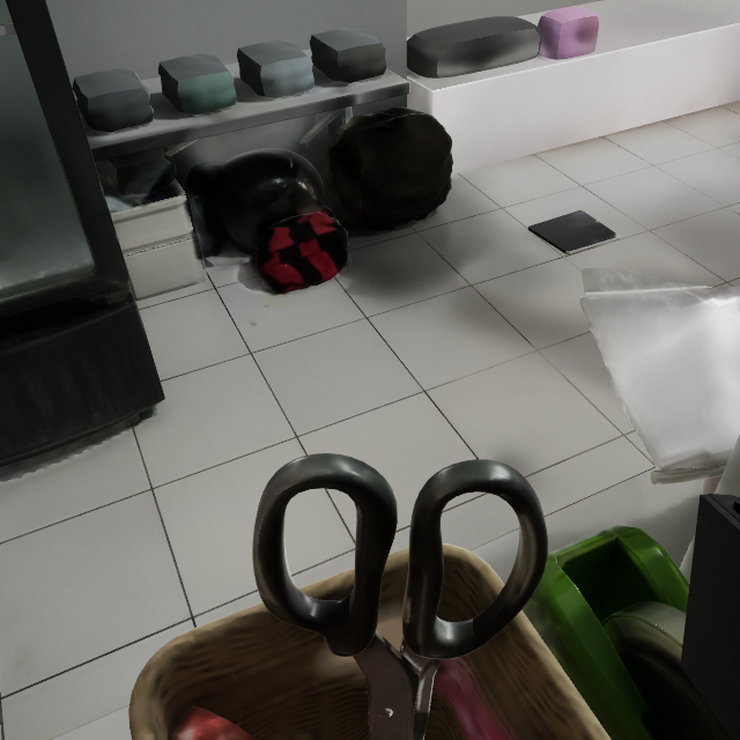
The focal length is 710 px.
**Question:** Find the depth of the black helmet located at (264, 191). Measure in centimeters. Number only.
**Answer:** 185.2

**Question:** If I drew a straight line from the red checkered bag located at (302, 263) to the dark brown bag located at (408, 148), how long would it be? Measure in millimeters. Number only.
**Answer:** 448

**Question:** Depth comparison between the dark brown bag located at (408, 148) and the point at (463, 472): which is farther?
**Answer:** dark brown bag located at (408, 148)

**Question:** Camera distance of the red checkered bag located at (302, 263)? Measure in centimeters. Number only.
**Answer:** 183.3

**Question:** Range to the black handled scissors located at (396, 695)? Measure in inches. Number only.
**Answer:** 9.5

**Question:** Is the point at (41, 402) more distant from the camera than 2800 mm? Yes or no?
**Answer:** No

